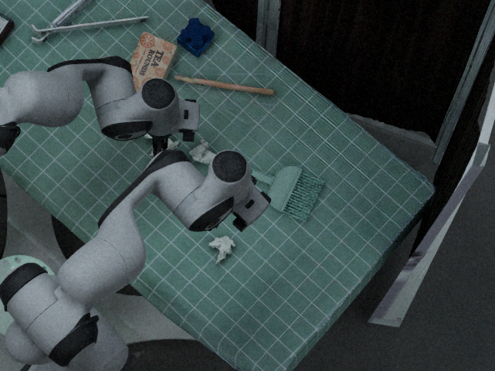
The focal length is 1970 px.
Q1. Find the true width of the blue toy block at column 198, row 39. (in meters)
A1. 0.07

